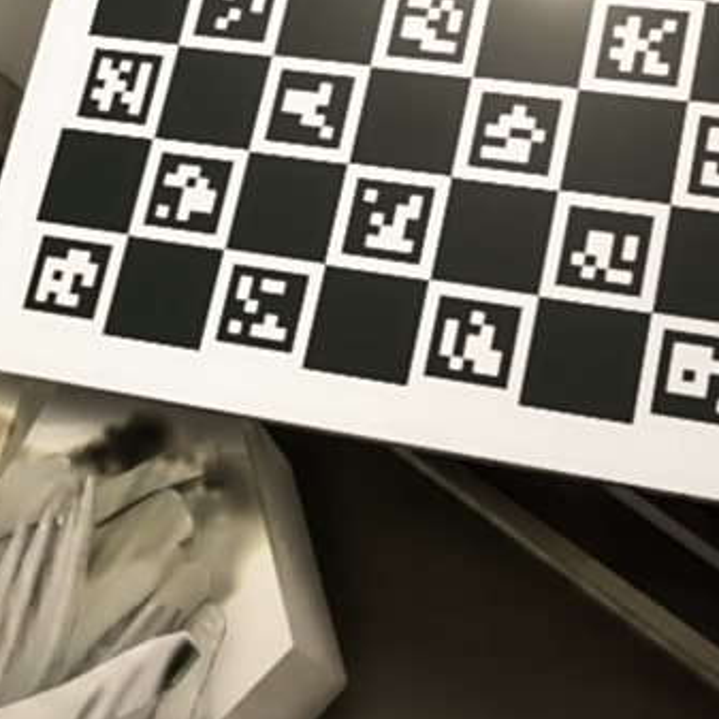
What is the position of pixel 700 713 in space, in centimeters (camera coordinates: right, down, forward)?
(6.6, 6.8, 34.8)

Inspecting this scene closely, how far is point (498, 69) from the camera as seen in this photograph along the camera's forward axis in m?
0.324

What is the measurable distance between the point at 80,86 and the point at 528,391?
11.0 cm

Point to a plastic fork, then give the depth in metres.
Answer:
(13, 675), 0.322 metres

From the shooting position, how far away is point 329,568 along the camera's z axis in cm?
37.3

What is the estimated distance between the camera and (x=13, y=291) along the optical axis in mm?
336

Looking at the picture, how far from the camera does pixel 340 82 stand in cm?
33.1

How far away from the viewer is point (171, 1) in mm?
344

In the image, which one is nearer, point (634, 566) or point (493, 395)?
point (493, 395)

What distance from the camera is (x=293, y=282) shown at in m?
0.323

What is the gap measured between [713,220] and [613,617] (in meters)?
0.090

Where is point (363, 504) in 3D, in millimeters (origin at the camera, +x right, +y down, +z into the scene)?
(1, 30, 374)

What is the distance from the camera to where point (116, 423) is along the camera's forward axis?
33.6 cm

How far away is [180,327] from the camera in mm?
326

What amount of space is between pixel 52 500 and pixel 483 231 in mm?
96

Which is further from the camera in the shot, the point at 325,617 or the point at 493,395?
the point at 325,617

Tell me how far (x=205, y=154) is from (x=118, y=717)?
0.105 metres

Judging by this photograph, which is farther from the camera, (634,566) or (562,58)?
(634,566)
